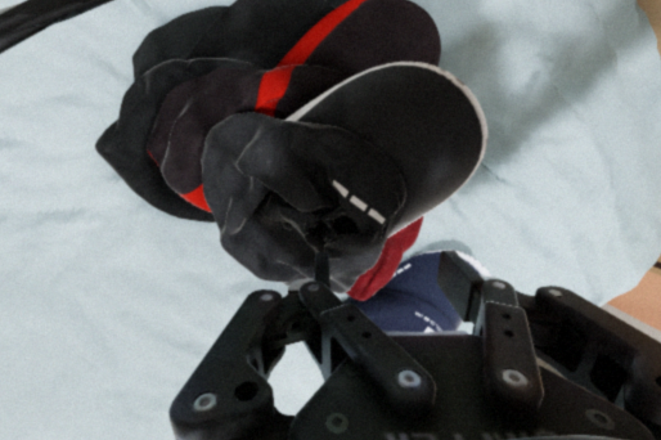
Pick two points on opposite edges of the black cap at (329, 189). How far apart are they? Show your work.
True size ≈ 21.9 cm
Opposite edges: (218, 227), (487, 136)
Size in pixels = √((487 − 218)² + (227 − 136)²) = 284 px
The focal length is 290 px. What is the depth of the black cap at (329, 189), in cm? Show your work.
Depth = focal length × true size / size in pixels = 290 × 21.9 / 284 = 22.4 cm
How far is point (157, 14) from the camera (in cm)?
26.9
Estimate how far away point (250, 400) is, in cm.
7.1
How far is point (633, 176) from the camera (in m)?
0.397
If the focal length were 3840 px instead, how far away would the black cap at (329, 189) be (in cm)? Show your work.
Depth = focal length × true size / size in pixels = 3840 × 21.9 / 284 = 296.1 cm
